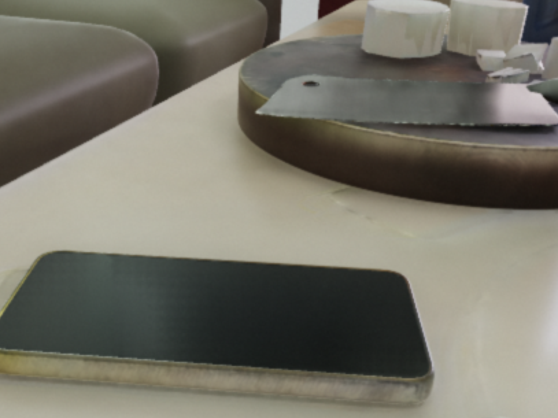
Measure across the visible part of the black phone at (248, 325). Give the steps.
Actual size ~ 16.3 cm
Opposite edges: (2, 307), (426, 339)
Apparent size = sqrt((426 - 2)**2 + (339 - 307)**2) = 425 px
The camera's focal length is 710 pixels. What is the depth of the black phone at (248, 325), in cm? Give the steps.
Depth = focal length * actual size / apparent size = 710 * 16.3 / 425 = 27.2 cm
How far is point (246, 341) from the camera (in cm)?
26.1
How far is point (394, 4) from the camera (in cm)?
57.5
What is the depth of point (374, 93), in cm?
45.4
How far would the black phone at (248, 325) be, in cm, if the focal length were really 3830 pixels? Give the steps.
Depth = focal length * actual size / apparent size = 3830 * 16.3 / 425 = 146.9 cm
